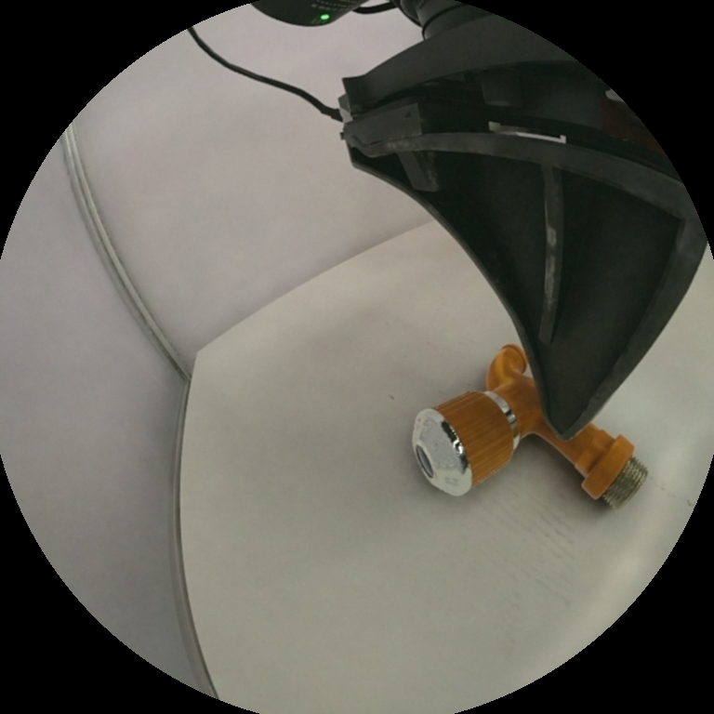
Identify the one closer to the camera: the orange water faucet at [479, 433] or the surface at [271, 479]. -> the orange water faucet at [479, 433]
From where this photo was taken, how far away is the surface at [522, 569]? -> 0.057 m
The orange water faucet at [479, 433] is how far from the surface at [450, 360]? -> 0.094 m
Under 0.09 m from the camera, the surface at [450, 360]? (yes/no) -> no
